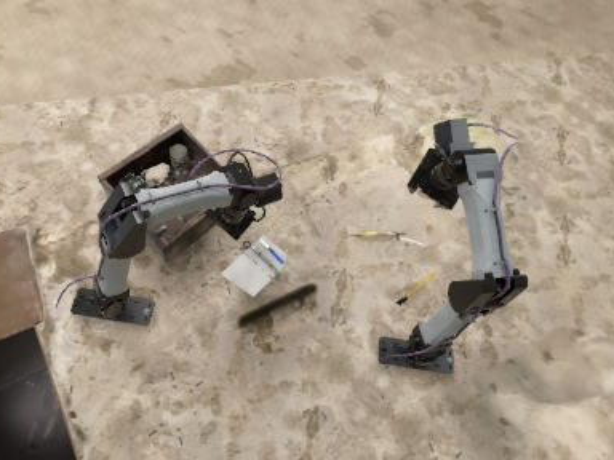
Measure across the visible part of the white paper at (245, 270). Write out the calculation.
Actual size ≈ 10.8 cm
Edge pixels: (235, 260), (262, 287)
Apparent size = √((262 - 235)² + (287 - 260)²) = 38 px
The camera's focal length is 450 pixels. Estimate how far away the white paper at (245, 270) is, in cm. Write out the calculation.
Depth = focal length × actual size / apparent size = 450 × 10.8 / 38 = 127.9 cm
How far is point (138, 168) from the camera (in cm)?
128.7
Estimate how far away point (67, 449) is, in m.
1.005
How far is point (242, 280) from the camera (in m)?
1.233
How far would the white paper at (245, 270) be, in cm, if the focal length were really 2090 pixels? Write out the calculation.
Depth = focal length × actual size / apparent size = 2090 × 10.8 / 38 = 594.0 cm
